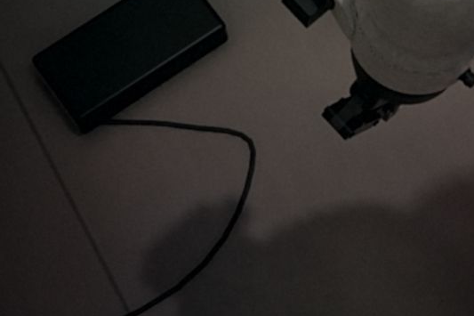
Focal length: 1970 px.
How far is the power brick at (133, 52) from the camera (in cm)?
199.1
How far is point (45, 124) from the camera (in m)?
1.992
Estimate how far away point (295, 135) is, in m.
1.991
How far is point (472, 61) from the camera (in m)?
1.259
